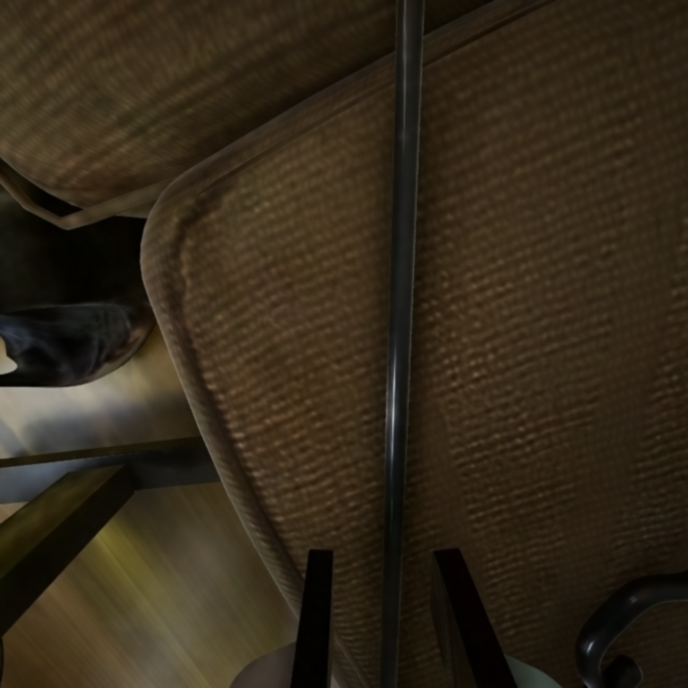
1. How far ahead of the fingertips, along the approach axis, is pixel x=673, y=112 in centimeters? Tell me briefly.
1.2 cm forward.
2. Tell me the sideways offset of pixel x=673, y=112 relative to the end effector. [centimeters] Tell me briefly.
Roughly 6.9 cm right for pixel x=673, y=112.
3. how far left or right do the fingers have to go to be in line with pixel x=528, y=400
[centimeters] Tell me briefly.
It comes to 4.3 cm right.
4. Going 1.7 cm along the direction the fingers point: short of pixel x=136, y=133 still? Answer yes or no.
yes
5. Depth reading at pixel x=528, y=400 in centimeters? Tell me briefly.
Around 9.7 cm.
